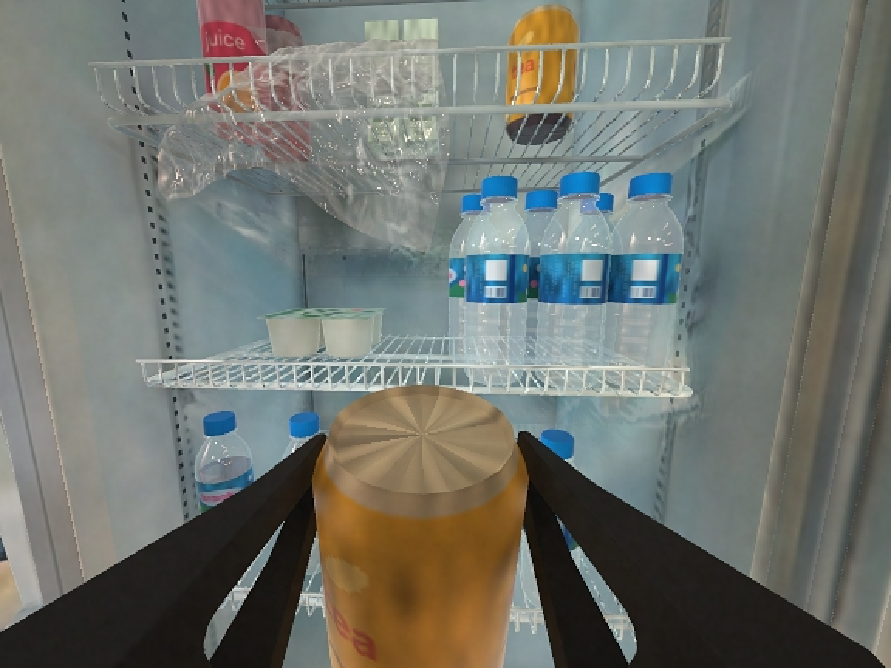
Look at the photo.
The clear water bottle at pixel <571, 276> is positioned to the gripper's right.
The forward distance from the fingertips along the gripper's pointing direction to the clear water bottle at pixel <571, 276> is 17.3 cm.
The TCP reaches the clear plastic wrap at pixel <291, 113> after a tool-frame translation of 8.2 cm to the left, 11.4 cm up and 16.8 cm forward.
